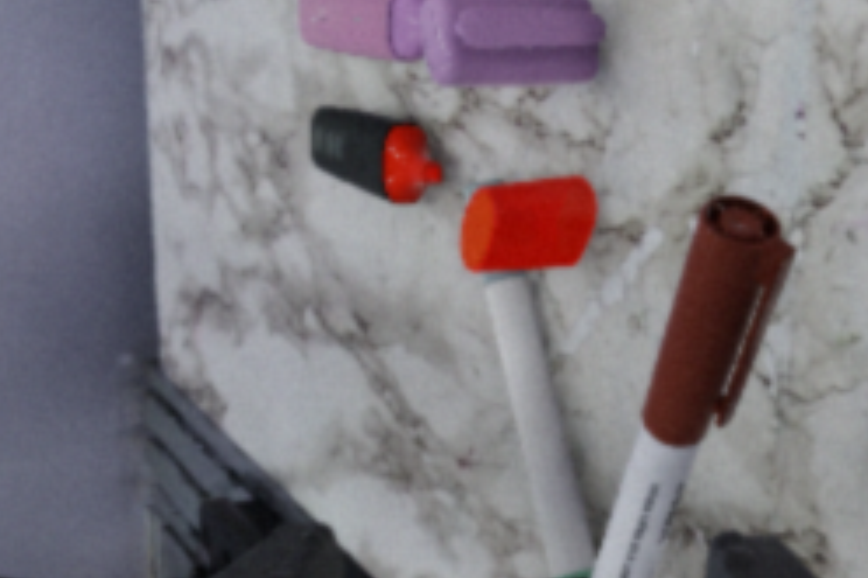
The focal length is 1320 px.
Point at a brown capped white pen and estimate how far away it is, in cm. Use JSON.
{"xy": [729, 260], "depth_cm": 17.7}
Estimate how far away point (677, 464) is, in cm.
20.5
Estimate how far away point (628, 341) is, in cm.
35.1
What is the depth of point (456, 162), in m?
0.421
